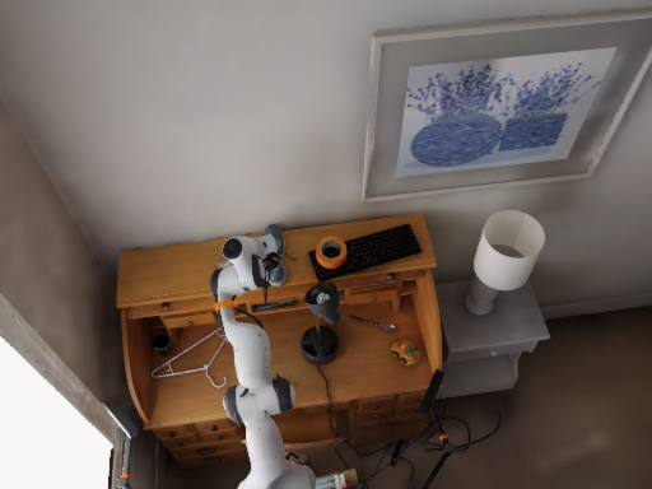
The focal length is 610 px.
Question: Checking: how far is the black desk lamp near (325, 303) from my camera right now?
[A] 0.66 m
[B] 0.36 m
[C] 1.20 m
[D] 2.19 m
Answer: [D]

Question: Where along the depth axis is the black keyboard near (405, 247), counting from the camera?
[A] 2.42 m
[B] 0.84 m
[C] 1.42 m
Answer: [A]

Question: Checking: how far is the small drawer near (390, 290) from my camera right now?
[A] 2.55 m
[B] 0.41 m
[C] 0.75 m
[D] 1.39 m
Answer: [A]

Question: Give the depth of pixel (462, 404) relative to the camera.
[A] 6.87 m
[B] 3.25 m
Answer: [B]

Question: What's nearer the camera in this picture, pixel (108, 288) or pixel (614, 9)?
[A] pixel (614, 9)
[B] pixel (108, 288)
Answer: [A]

